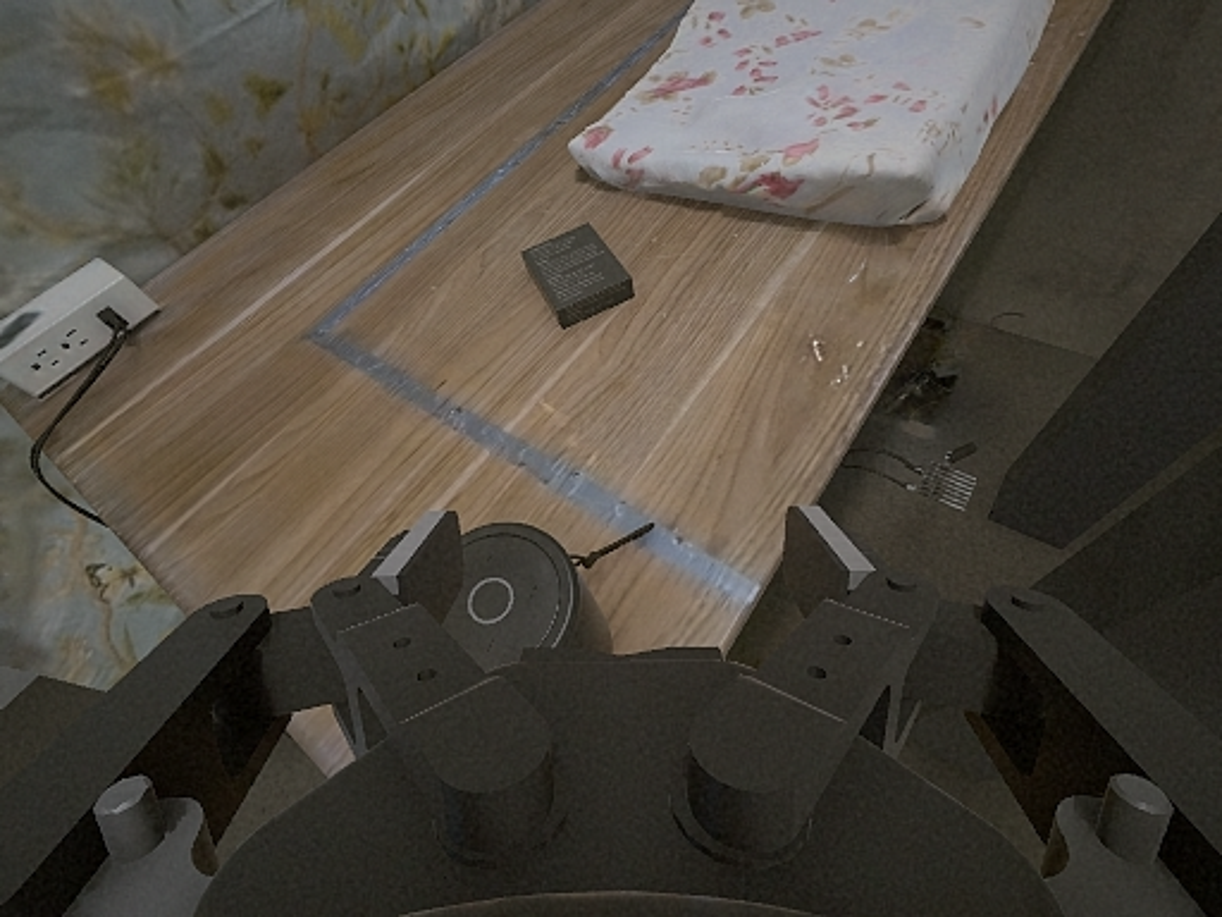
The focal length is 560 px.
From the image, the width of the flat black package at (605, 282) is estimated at 7 cm.
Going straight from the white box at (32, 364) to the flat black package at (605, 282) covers 55 cm.
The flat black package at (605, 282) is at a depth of 47 cm.
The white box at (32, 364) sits 53 cm from the camera.
